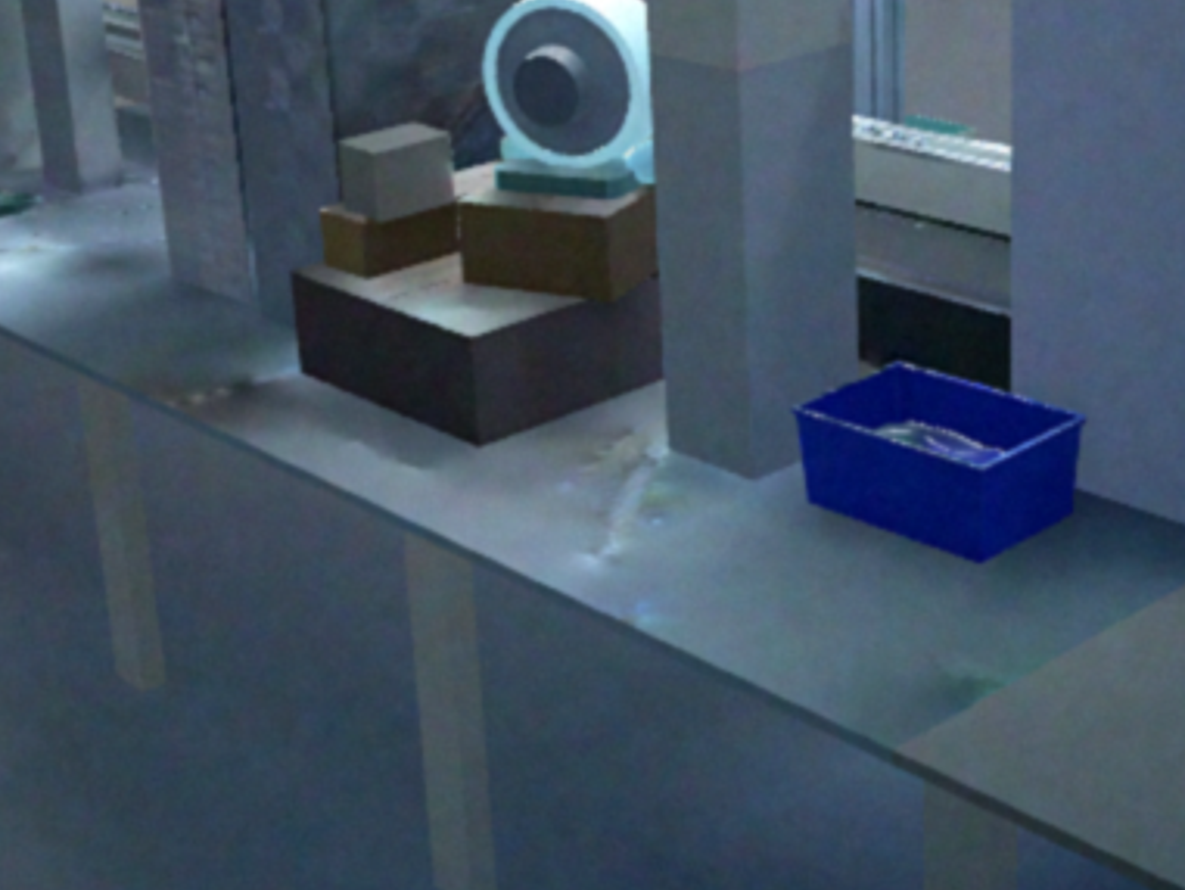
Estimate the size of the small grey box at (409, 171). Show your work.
Physical size: about 14.1 cm
Edges: (342, 176), (453, 168)
Apparent size = sqrt((453 - 342)^2 + (176 - 168)^2) = 111 px
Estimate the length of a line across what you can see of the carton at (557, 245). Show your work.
Physical size: about 12.0 cm
Edges: (557, 295), (559, 196)
Apparent size = sqrt((559 - 557)^2 + (295 - 196)^2) = 99 px
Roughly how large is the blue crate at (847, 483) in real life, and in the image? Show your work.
Physical size: about 30.2 cm
Edges: (796, 420), (1072, 500)
Apparent size = sqrt((1072 - 796)^2 + (500 - 420)^2) = 287 px
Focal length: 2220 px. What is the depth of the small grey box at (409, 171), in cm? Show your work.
Depth = focal length * physical size / apparent size = 2220 * 14.1 / 111 = 282.0 cm
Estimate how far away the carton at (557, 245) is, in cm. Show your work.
Depth = focal length * physical size / apparent size = 2220 * 12.0 / 99 = 269.1 cm
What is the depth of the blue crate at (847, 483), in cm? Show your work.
Depth = focal length * physical size / apparent size = 2220 * 30.2 / 287 = 233.6 cm
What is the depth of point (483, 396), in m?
2.60
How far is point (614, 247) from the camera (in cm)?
265.4
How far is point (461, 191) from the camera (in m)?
2.88
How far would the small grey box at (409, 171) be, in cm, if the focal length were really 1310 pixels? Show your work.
Depth = focal length * physical size / apparent size = 1310 * 14.1 / 111 = 166.4 cm
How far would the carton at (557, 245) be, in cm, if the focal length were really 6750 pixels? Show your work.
Depth = focal length * physical size / apparent size = 6750 * 12.0 / 99 = 818.2 cm
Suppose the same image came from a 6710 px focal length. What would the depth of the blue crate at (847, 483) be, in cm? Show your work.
Depth = focal length * physical size / apparent size = 6710 * 30.2 / 287 = 706.1 cm
